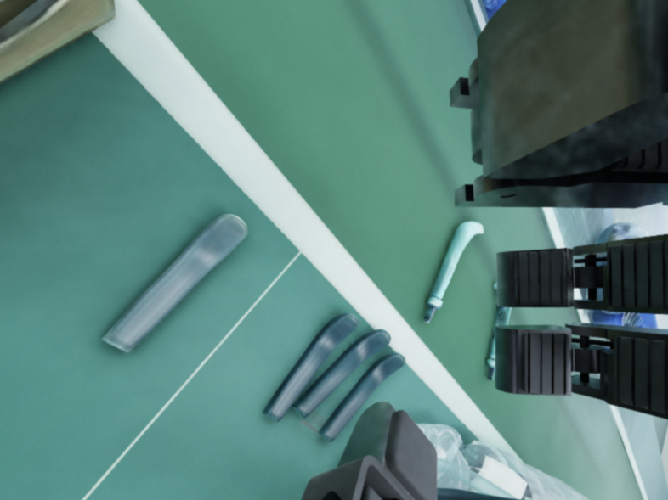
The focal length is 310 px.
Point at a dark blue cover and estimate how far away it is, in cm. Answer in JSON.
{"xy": [336, 327], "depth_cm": 33.0}
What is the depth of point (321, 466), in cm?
35.3
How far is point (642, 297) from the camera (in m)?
0.099
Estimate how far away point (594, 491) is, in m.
1.084
